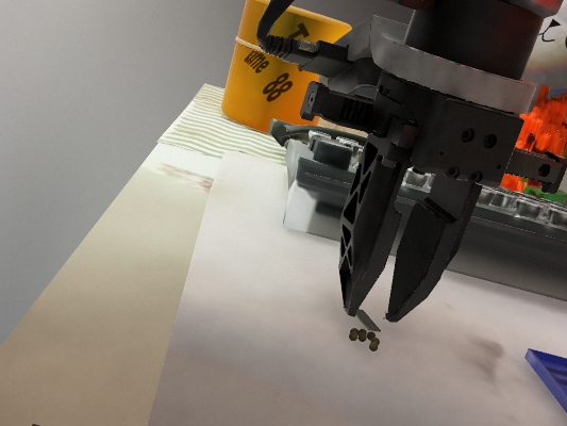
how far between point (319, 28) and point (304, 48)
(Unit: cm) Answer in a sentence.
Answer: It's about 36 centimetres.
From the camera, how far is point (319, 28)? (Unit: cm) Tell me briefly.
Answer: Roughly 73 centimetres from the viewpoint.
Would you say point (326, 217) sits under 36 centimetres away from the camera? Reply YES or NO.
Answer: NO
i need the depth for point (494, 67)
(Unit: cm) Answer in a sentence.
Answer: It's 32 centimetres away.
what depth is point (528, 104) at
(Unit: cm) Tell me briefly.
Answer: 33 centimetres.
